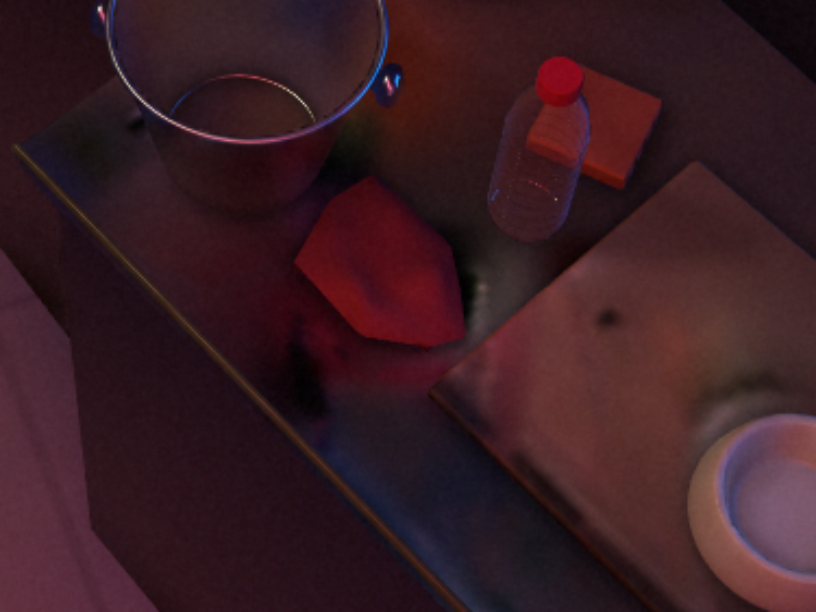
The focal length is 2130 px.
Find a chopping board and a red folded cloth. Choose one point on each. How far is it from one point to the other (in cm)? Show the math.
Chopping board: at (662, 297), depth ~ 152.7 cm
Red folded cloth: at (368, 275), depth ~ 153.2 cm
Offset in the image plane ~ 21.1 cm
Depth offset = 153.2 - 152.7 = 0.5 cm
Distance = sqrt(offset in the image plane**2 + depth offset**2) = sqrt(21.1**2 + 0.5**2) = 21.1 cm
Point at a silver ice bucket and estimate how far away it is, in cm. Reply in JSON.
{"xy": [233, 131], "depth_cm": 161.5}
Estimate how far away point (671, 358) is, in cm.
150.1
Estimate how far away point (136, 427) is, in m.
1.880
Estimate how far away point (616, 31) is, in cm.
166.9
